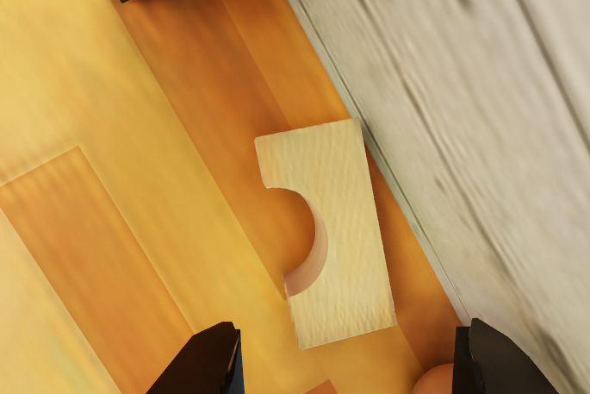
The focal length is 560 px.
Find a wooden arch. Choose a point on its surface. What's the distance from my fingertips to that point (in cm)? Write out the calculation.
Where the fingertips would meet: at (348, 351), depth ≈ 13.9 cm
Wooden arch: at (332, 159), depth ≈ 15.4 cm
Ahead = object depth - fingertip depth = 15.4 - 13.9 = 1.5 cm
Right of the fingertips ≈ -0.4 cm
Down from the fingertips ≈ -4.9 cm
Distance = sqrt(ahead^2 + right^2 + down^2) = sqrt(1.5^2 + (-0.4)^2 + (-4.9)^2) = 5.1 cm
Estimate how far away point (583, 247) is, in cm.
8.2
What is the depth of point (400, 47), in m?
0.107
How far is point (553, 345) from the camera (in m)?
0.118
